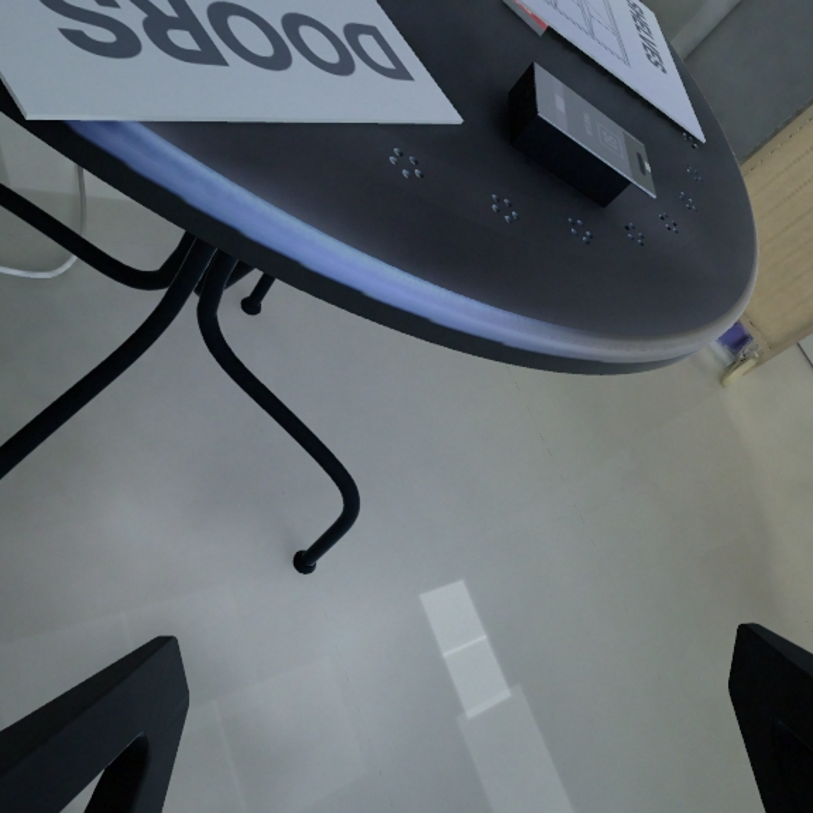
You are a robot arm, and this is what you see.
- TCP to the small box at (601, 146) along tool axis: 31 centimetres
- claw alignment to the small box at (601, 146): 8 centimetres to the right / 7 centimetres up
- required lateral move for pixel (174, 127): left
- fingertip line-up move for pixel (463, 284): 0 centimetres to the right / 2 centimetres up
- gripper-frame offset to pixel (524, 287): 3 centimetres to the right / 1 centimetre up / 21 centimetres forward
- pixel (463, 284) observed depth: 28 centimetres
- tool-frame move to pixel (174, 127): 9 centimetres to the left / 8 centimetres up / 16 centimetres forward
